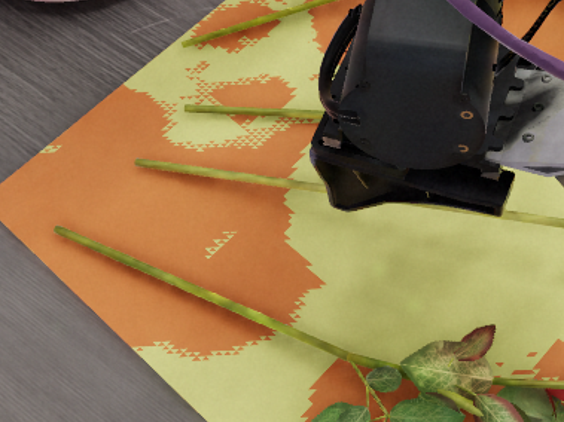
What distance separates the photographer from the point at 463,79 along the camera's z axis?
37.3cm

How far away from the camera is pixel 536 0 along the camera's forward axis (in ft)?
2.358

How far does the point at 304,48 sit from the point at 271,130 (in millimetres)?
70

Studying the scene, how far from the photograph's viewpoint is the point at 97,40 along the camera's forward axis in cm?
73.2

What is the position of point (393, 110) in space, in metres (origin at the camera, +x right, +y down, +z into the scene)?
(0.042, -0.038, 0.386)

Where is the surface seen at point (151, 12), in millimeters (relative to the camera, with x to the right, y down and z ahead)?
(-94, -143, 741)

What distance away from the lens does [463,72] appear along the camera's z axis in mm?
363

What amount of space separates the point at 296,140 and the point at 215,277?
0.108 meters

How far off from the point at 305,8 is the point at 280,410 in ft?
0.924

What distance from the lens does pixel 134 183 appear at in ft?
2.210

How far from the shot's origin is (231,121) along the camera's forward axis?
0.690 m

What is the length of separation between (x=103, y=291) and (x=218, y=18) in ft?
0.707

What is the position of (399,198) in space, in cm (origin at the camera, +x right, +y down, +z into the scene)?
(6.2, -0.7, 54.3)

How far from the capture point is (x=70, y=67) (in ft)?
2.372

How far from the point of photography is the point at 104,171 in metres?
0.679

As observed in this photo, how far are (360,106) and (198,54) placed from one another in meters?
0.348

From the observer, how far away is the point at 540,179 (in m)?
0.653
